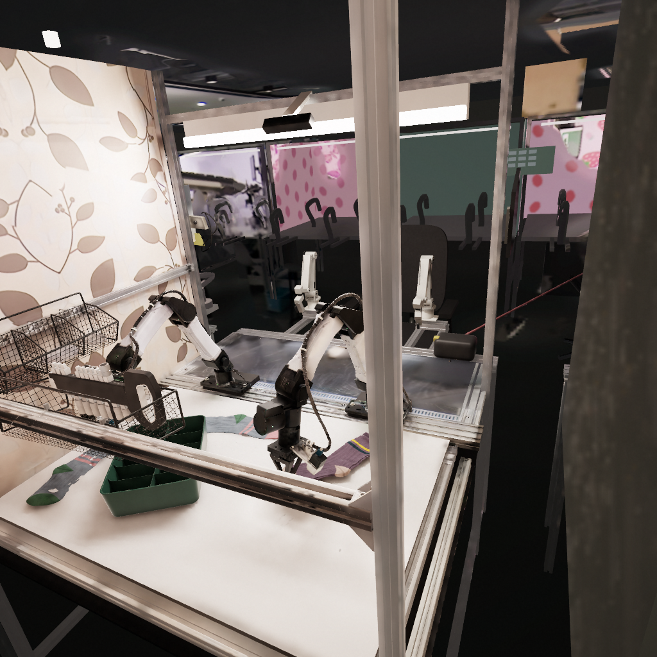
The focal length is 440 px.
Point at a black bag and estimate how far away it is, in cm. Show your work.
Position in the image: (450, 348)
Edge pixels: (433, 344), (476, 348)
Apparent span = √((476 - 433)² + (348 - 344)²) = 43 px
Physical span ≈ 16.5 cm
Depth = focal length · physical span / apparent span = 440 · 16.5 / 43 = 168.8 cm
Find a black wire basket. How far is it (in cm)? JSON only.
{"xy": [75, 341], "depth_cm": 125.5}
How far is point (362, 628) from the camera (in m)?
0.810
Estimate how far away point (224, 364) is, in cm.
160.4
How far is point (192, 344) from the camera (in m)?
1.969
